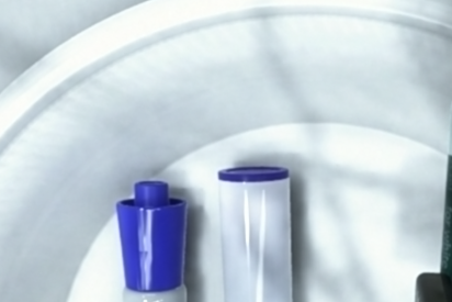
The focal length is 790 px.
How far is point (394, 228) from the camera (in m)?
0.22
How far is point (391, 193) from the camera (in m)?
0.22
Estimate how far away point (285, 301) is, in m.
0.21
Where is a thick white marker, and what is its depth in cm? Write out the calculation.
Location: (263, 208)
Opposite edges: (222, 281), (291, 277)
Size in pixels = sqrt((291 - 222)^2 + (281 - 277)^2) = 69 px
True size ≈ 1.8 cm
Distance from the camera = focal length * true size / size in pixels = 790 * 1.8 / 69 = 20.6 cm
